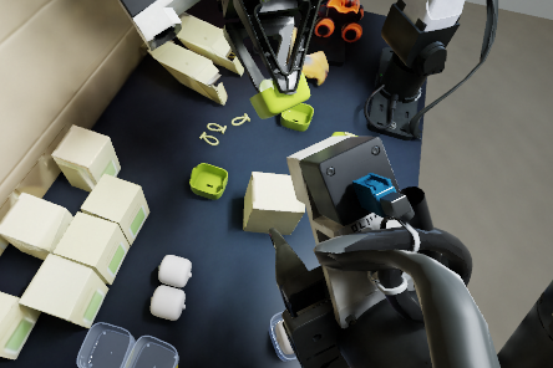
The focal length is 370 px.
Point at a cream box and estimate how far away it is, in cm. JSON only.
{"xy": [80, 157], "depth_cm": 44.7}
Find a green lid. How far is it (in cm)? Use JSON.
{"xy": [267, 98], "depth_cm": 27.7}
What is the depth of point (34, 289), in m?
0.361
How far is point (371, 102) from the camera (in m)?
0.595
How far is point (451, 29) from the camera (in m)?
0.481
